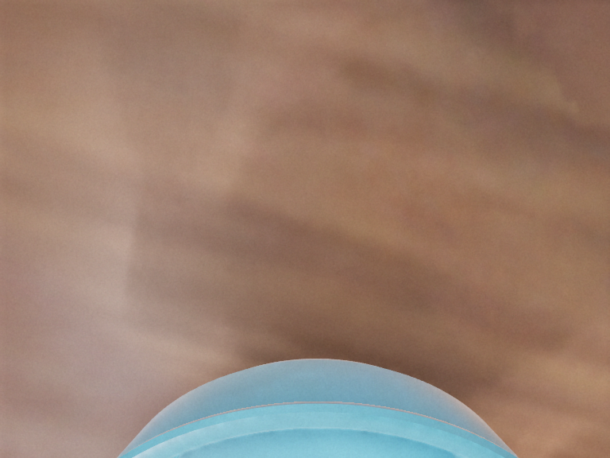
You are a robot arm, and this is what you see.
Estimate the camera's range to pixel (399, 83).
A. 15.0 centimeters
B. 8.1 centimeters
B. 8.1 centimeters
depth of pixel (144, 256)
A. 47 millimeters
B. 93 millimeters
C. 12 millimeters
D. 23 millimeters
B. 93 millimeters
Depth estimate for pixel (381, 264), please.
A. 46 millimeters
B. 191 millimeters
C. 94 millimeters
C. 94 millimeters
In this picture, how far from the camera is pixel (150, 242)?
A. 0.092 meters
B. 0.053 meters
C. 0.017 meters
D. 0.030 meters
A. 0.092 meters
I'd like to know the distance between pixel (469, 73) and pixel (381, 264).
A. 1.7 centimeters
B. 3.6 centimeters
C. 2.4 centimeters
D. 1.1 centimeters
B. 3.6 centimeters
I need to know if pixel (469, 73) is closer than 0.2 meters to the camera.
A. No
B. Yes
B. Yes
